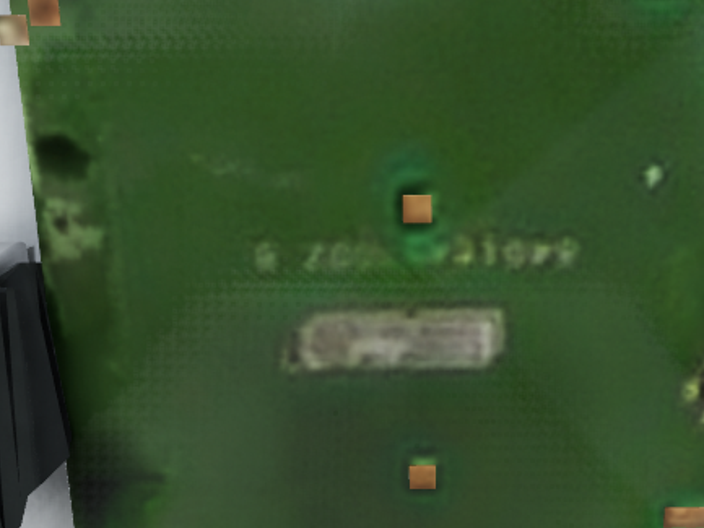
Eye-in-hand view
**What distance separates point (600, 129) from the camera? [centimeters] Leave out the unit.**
7.5

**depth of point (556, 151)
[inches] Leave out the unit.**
3.0

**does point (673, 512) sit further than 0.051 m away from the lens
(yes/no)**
Yes.

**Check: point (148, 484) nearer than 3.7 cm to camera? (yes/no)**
No.

